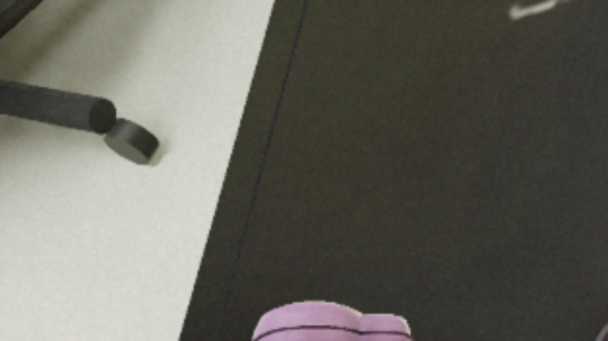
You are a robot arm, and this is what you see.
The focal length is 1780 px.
the depth at pixel [392, 57]? Answer in a sentence. -> The camera sees pixel [392, 57] at a depth of 18.5 inches.
Give the depth of pixel [496, 243] relative to the camera. Answer in a sentence. -> Pixel [496, 243] lies at roughly 15.9 inches from the camera.
Identify whichever of pixel [469, 88] and pixel [16, 175] lies farther from the camera. Answer in a sentence. -> Looking at pixel [469, 88] and pixel [16, 175], the one further back is pixel [16, 175].
In the actual world, pixel [16, 175] is how far from pixel [454, 258]? Answer in a sentence. -> As the crow flies, pixel [16, 175] to pixel [454, 258] is 67.7 inches.
Does the camera see pixel [248, 132] from a shorter distance than pixel [159, 316]? -> yes
How far away from the viewer does pixel [454, 258] sit? Answer in a sentence. -> Pixel [454, 258] has a depth from the camera of 16.2 inches.
Taking depth into account, what's the distance between pixel [248, 132] and pixel [469, 88]? Answer in a sentence. -> A straight line from pixel [248, 132] to pixel [469, 88] would be 3.0 inches long.
